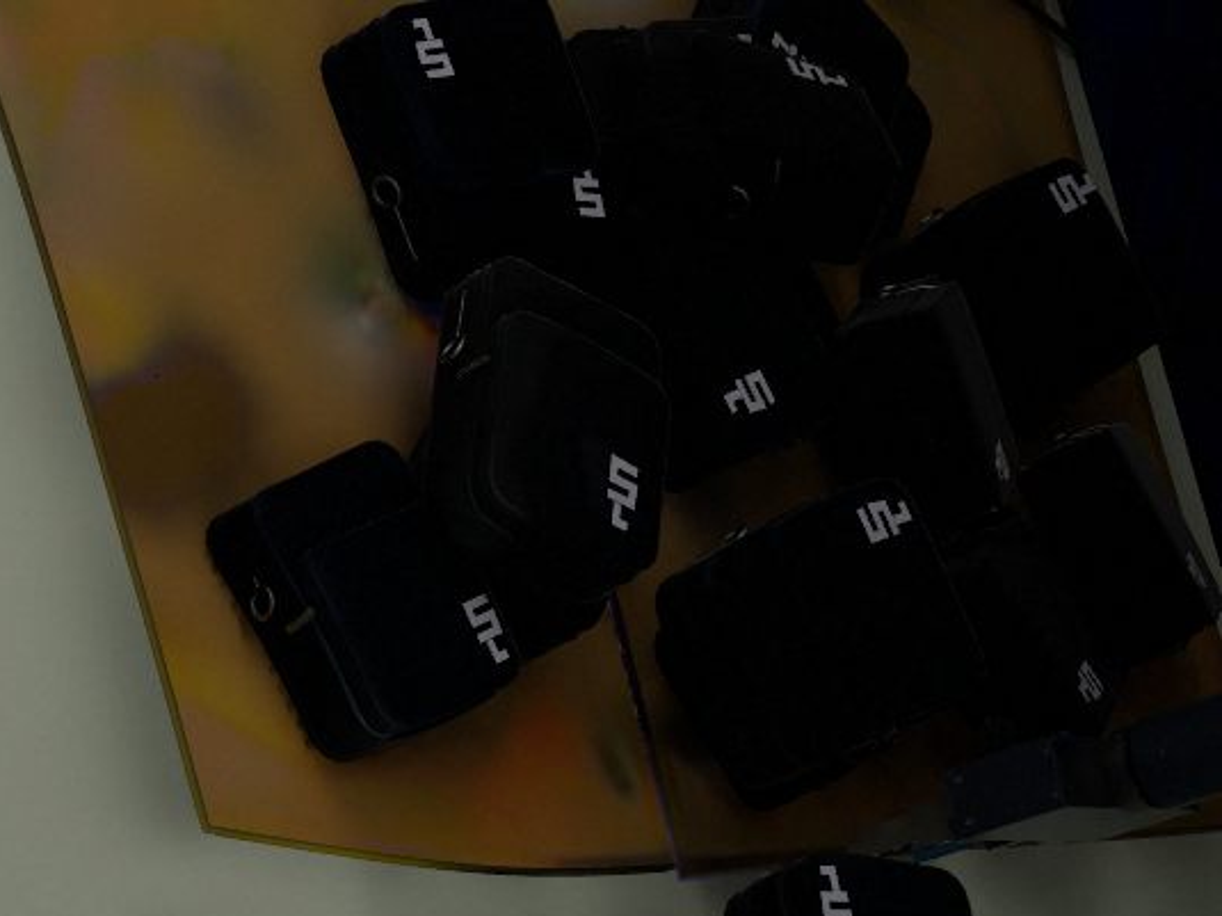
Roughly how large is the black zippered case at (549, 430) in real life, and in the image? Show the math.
Actual span ~ 19.0 cm
Endpoints: (531, 593), (566, 283)
Apparent span = sqrt((566 - 531)**2 + (593 - 283)**2) = 312 px
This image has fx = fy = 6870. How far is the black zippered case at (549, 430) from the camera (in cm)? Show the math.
Depth = focal length * actual span / apparent span = 6870 * 19.0 / 312 = 418.4 cm
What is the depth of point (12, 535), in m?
3.84
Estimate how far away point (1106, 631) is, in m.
4.23
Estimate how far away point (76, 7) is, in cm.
400.4
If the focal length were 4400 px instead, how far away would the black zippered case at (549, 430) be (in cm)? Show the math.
Depth = focal length * actual span / apparent span = 4400 * 19.0 / 312 = 267.9 cm
